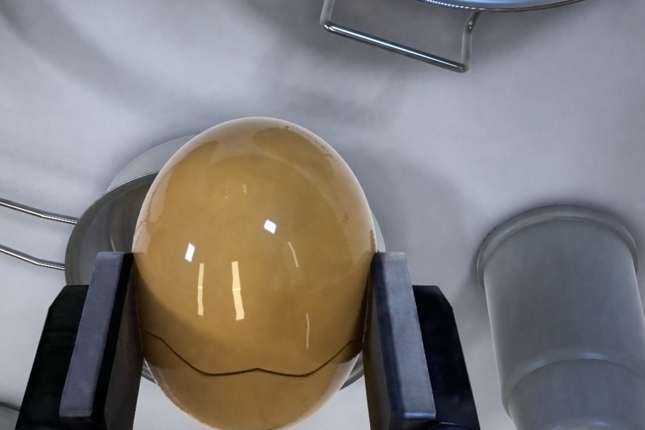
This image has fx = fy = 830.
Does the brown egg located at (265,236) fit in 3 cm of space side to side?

nope

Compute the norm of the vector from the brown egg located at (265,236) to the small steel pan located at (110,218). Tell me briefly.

14.5 cm

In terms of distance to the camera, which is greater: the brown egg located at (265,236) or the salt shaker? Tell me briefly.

The salt shaker is more distant.

